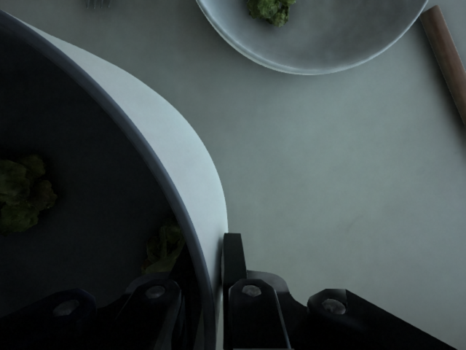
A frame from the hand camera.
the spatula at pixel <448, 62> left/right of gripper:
right
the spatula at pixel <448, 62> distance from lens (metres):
0.226
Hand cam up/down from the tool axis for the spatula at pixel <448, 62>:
up
